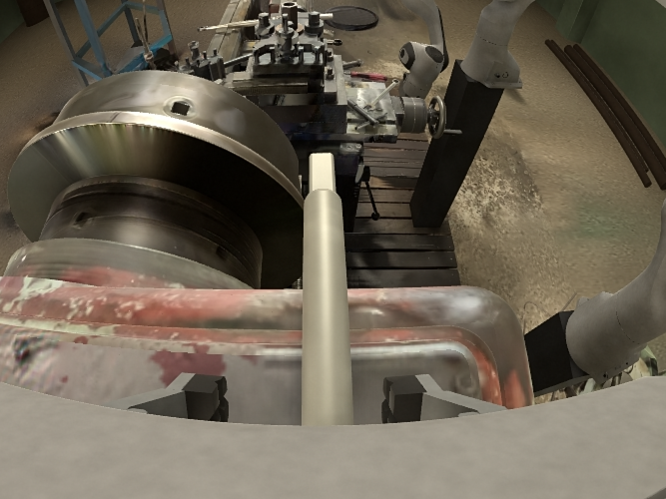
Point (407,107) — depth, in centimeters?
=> 88.5 cm
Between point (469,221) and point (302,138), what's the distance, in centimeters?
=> 127.8 cm
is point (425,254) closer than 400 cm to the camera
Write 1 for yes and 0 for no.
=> 1
